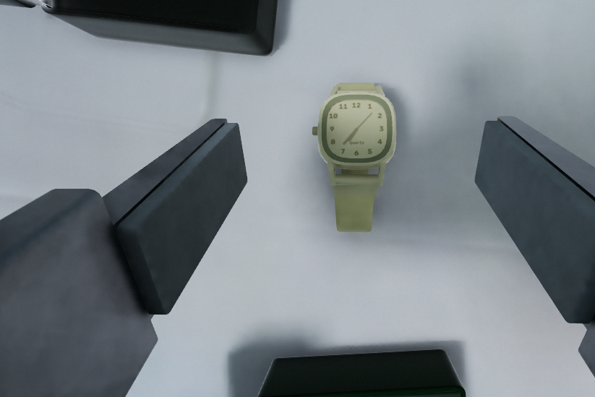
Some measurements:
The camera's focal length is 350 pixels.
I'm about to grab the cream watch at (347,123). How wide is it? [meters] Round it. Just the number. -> 0.03
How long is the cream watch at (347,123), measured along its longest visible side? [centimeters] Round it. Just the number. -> 7
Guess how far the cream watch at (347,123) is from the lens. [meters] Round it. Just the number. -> 0.15
